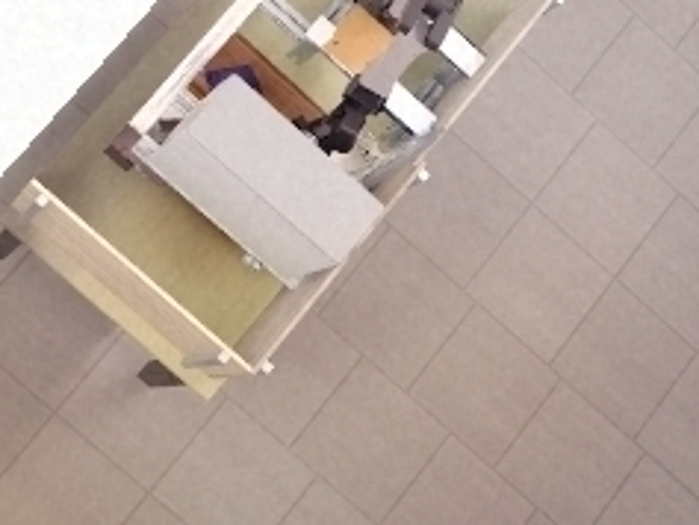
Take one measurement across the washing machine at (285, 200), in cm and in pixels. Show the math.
Physical span: about 38.9 cm
Edges: (188, 114), (347, 255)
Apparent span = sqrt((347 - 188)^2 + (255 - 114)^2) = 213 px
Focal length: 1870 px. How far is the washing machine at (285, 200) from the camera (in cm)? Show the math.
Distance = focal length * physical span / apparent span = 1870 * 38.9 / 213 = 341.5 cm
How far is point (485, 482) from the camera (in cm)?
484.2
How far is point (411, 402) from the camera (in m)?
4.823
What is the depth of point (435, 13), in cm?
354.0
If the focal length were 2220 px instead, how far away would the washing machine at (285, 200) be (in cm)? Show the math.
Distance = focal length * physical span / apparent span = 2220 * 38.9 / 213 = 405.4 cm
